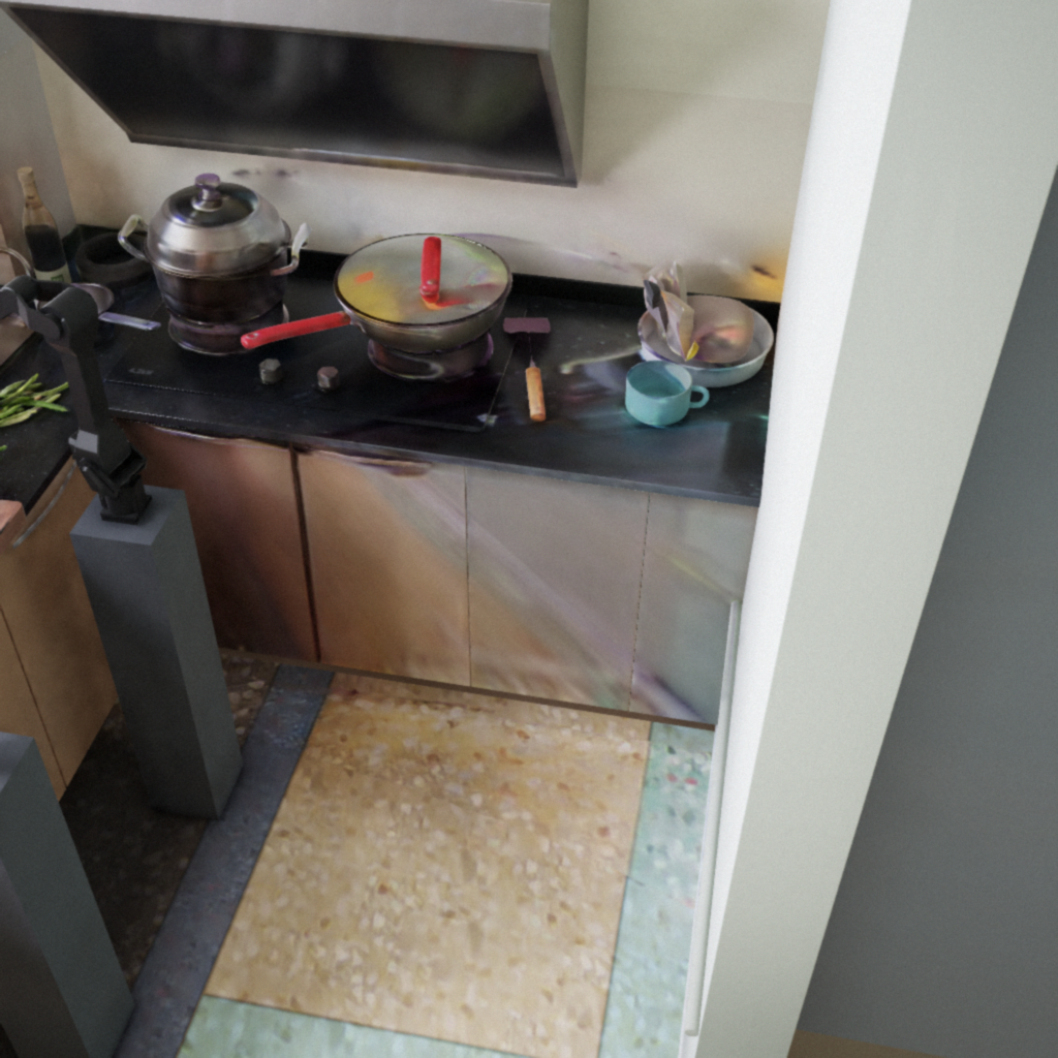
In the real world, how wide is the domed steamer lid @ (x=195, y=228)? My estimate is 0.8 feet.
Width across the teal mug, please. Maybe 0.5 feet.
